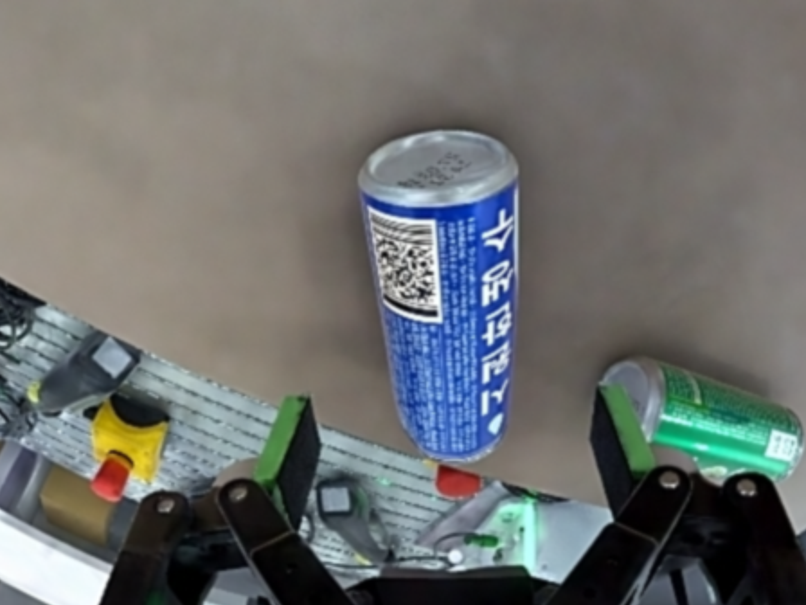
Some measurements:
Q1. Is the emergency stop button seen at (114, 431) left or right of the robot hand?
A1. Left

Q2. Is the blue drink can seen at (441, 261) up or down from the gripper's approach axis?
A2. Up

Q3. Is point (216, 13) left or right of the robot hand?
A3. Left

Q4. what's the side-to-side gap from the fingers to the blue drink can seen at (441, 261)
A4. Left 0.005 metres

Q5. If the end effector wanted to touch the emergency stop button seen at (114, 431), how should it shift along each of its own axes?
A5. Left 0.323 metres, down 0.214 metres, forward 0.189 metres

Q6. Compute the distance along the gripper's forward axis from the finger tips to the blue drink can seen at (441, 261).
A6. About 0.011 metres

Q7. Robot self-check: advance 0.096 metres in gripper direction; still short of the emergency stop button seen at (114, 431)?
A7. Yes

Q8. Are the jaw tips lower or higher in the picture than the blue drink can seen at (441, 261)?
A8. Lower

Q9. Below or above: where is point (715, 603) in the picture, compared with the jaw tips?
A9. Below

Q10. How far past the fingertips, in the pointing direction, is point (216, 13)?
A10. About 0.046 metres

